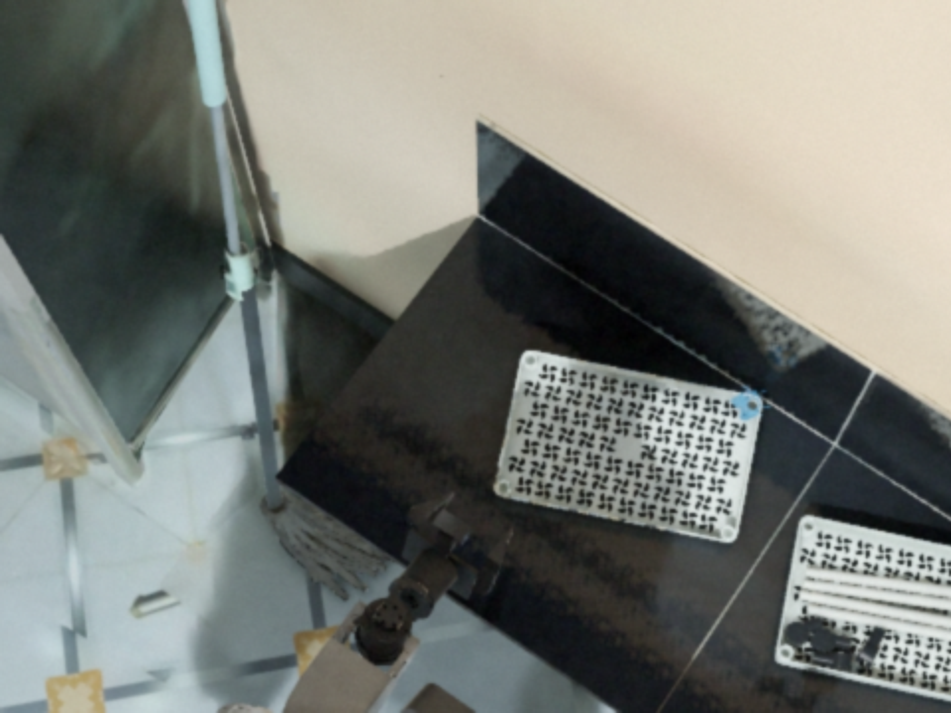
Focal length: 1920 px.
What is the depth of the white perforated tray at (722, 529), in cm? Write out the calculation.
Actual size ≈ 33.4 cm
Edges: (509, 419), (750, 467)
Apparent size = √((750 − 509)² + (467 − 419)²) = 246 px
Depth = focal length × actual size / apparent size = 1920 × 33.4 / 246 = 260.7 cm
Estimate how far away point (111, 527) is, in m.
3.385
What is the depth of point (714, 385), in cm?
266.8
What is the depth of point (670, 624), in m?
2.547
